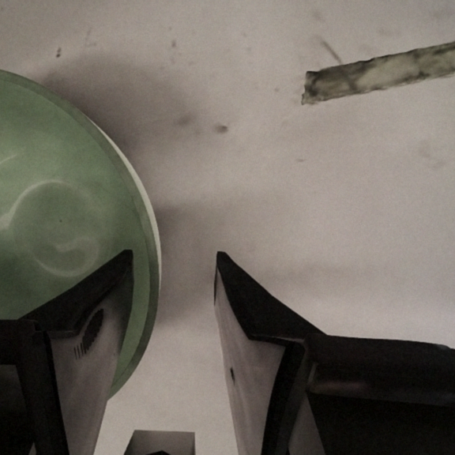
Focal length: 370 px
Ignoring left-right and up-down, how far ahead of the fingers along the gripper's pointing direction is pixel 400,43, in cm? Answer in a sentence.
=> Along where the gripper points, the separation between its tips and pixel 400,43 is 4.2 centimetres.
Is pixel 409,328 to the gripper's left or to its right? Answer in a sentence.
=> With the gripper as reference, pixel 409,328 sits to the right.
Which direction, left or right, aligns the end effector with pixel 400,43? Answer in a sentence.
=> To center on pixel 400,43, the arm must translate right.
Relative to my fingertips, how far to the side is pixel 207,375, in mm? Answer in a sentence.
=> The left/right displacement of pixel 207,375 relative to the tool tip is 15 millimetres right.
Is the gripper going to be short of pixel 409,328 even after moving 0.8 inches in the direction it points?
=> no
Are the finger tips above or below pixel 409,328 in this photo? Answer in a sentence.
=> The finger tips appear above pixel 409,328 in the photo.
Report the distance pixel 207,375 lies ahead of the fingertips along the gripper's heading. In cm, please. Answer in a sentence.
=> Projected onto the approach axis, the distance from the fingertips to pixel 207,375 comes to 1.8 centimetres.
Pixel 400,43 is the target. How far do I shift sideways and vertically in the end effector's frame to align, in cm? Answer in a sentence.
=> The in-plane displacement from the gripper axis to pixel 400,43 amounts to 8.3 centimetres right and 7.1 centimetres up.
